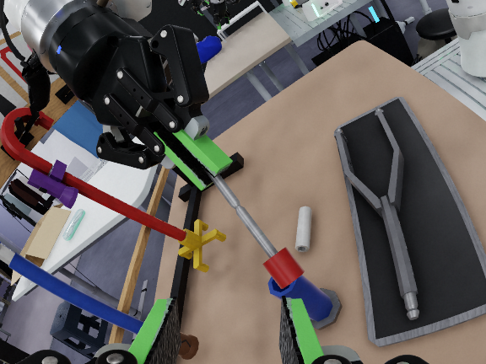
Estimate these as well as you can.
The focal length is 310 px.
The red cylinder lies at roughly 18.6 cm from the camera.
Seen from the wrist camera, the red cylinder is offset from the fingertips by 3.1 cm to the right.
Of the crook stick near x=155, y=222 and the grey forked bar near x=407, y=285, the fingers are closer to the grey forked bar.
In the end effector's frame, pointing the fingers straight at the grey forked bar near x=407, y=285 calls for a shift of 15.6 cm to the right and 5.1 cm down.
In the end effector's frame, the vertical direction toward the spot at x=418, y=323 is down.
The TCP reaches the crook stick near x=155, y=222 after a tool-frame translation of 11.4 cm to the left, 2.8 cm down and 29.1 cm forward.
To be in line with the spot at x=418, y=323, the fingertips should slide 16.6 cm to the right.
